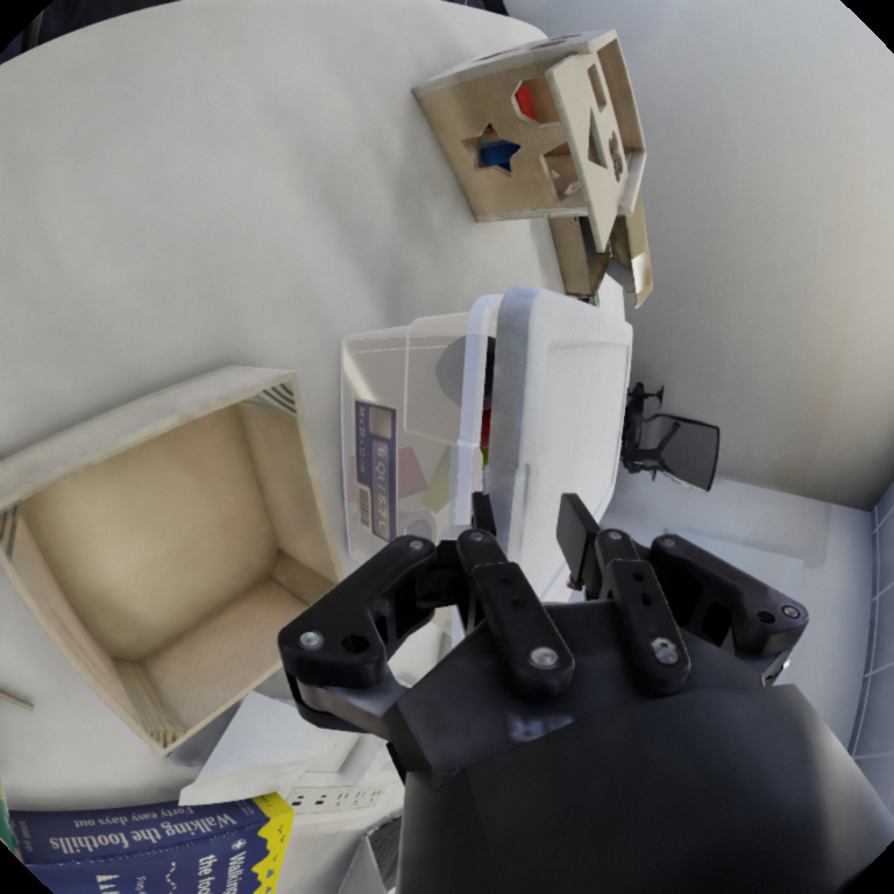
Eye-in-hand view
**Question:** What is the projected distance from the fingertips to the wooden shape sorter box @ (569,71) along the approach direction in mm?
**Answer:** Something like 57 millimeters.

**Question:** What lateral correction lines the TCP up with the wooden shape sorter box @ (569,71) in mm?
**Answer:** 37 millimeters to the right, roughly.

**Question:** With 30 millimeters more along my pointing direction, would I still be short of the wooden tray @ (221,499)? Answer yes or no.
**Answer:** no

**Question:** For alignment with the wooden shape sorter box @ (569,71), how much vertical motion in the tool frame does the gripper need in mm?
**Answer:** The wooden shape sorter box @ (569,71) is 236 millimeters up.

